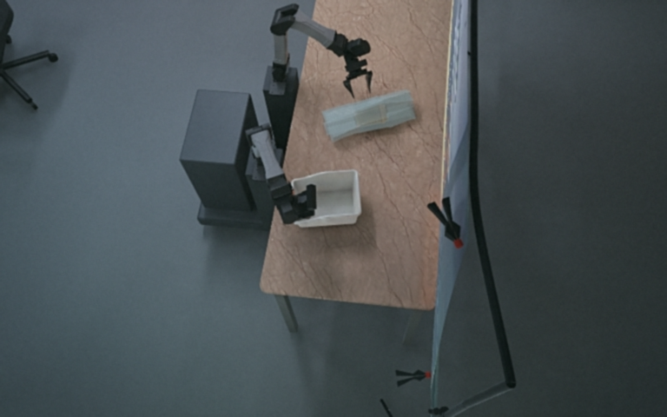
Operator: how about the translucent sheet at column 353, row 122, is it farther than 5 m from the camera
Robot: no
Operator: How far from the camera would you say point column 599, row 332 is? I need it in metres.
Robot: 2.99 m
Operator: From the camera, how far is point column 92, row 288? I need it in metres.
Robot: 3.17 m
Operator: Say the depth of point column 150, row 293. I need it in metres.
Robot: 3.15 m
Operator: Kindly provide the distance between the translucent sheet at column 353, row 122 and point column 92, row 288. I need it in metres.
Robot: 1.67 m
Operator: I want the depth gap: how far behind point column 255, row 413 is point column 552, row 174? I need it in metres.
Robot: 0.49 m
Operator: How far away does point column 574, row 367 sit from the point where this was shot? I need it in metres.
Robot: 2.92 m
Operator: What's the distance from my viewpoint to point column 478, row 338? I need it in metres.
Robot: 2.99 m
